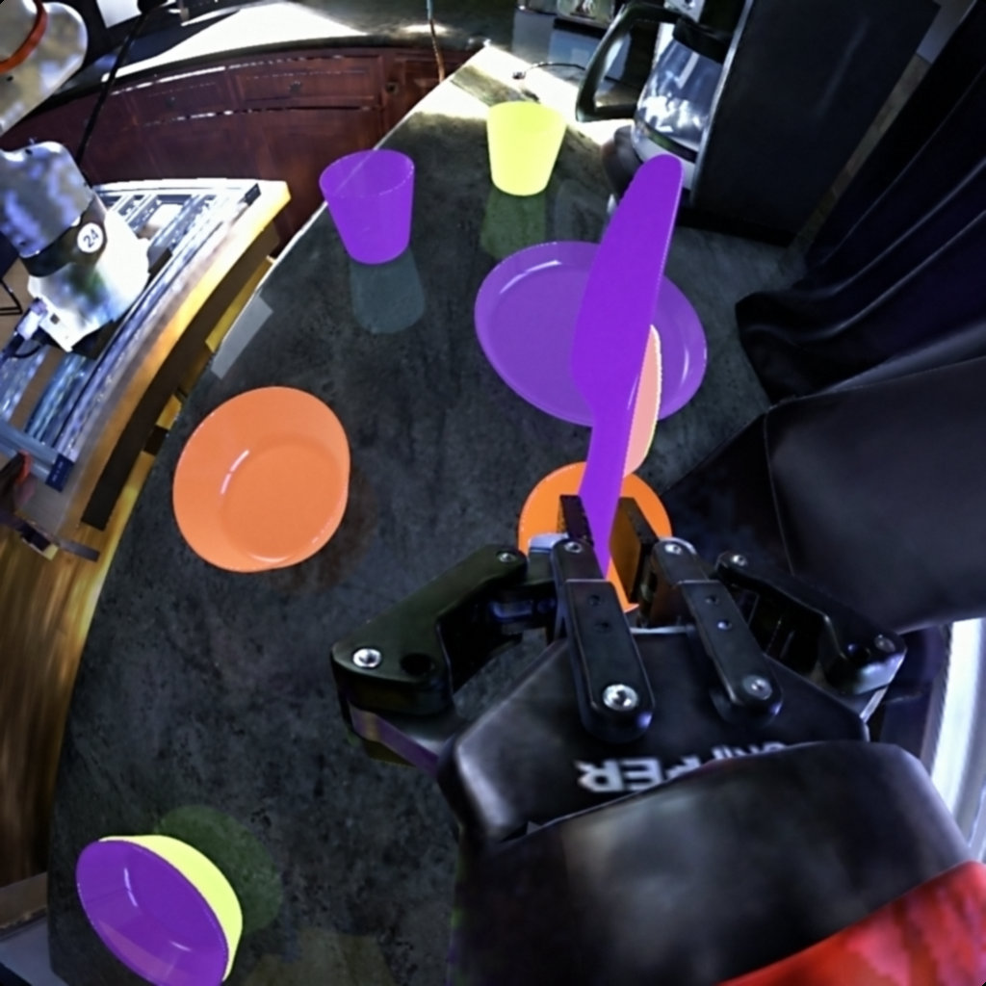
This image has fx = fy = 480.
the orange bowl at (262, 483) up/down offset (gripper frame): 38mm down
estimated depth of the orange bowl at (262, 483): 305mm
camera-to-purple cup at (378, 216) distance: 322mm
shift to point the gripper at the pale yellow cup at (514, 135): 26mm to the left; 236mm up
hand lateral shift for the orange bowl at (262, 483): 200mm to the left
